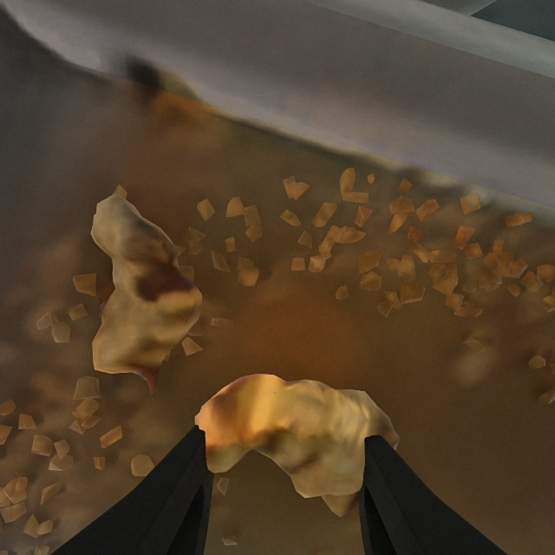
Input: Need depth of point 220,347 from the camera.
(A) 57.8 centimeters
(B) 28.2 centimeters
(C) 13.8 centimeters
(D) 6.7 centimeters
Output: C
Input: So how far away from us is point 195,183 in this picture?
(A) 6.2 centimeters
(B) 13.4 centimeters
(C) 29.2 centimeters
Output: B
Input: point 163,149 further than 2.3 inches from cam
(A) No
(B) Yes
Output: B
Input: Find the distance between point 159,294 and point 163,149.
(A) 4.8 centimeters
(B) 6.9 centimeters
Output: A
